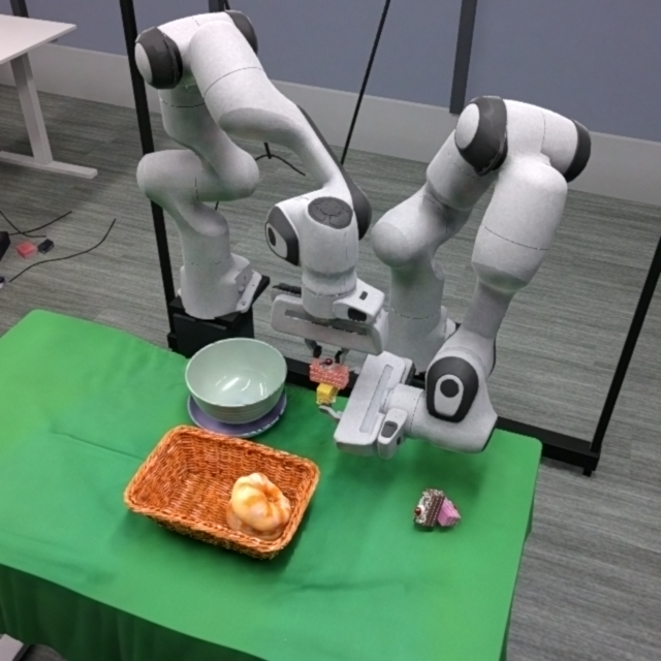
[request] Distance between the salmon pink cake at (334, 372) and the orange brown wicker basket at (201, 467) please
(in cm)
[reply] Around 32 centimeters.
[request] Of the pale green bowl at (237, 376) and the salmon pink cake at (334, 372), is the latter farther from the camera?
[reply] No
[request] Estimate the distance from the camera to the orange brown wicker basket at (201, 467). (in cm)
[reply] 139 centimeters or so.
